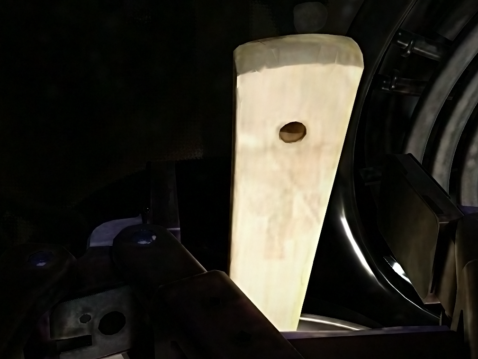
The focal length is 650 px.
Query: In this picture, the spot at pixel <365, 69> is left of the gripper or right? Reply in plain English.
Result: Measured against the claw, the spot at pixel <365, 69> lies right.
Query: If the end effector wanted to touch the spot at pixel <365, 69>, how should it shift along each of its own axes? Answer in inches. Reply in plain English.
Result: Measured from the fingertips in gripper coordinates, the spot at pixel <365, 69> lies 1.7in to the right, 0.5in up and 2.5in forward.
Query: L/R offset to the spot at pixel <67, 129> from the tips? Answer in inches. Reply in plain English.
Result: Measured sideways from the fingers, the position of the spot at pixel <67, 129> is 2.5in to the left.
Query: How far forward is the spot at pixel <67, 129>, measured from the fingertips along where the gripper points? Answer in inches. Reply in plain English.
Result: The approach depth from the fingertips to the spot at pixel <67, 129> is about 2.8in.
